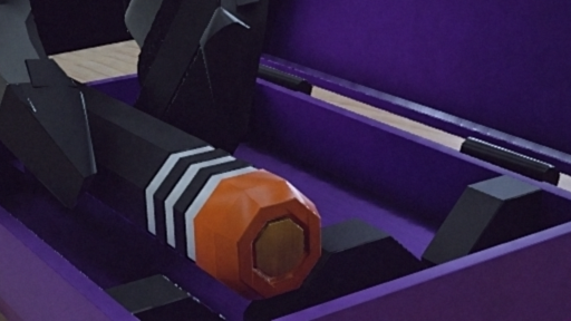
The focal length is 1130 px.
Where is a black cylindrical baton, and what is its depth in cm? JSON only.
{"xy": [160, 176], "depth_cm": 22.6}
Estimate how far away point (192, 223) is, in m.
0.21
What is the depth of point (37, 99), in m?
0.24
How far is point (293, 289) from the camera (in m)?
0.21
